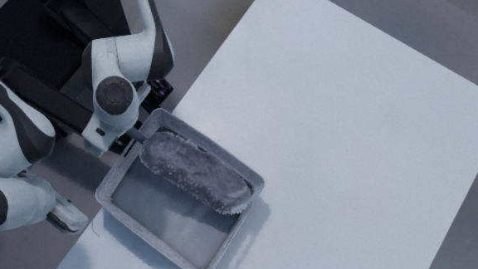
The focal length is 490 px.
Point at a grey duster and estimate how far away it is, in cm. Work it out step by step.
Position in the image: (177, 164)
Edges: (177, 185), (199, 149)
Apparent span = √((199 - 177)² + (185 - 149)²) = 42 px
Physical span ≈ 10.3 cm
Depth = focal length · physical span / apparent span = 490 · 10.3 / 42 = 120.2 cm
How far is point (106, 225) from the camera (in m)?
1.28
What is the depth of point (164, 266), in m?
1.24
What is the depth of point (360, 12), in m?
2.32
